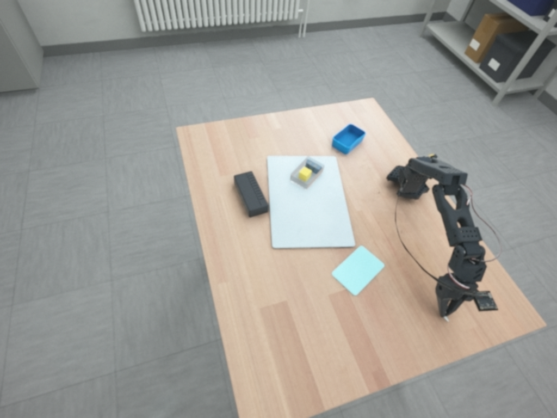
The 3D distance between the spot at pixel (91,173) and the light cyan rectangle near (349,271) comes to 1626 mm.
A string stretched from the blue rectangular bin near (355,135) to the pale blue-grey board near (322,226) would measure 360 mm.
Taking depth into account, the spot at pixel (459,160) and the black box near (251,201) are 1777 mm apart.
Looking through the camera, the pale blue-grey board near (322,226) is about 813 mm away.
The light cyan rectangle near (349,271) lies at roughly 750 mm from the camera.
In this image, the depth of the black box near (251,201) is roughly 811 mm.
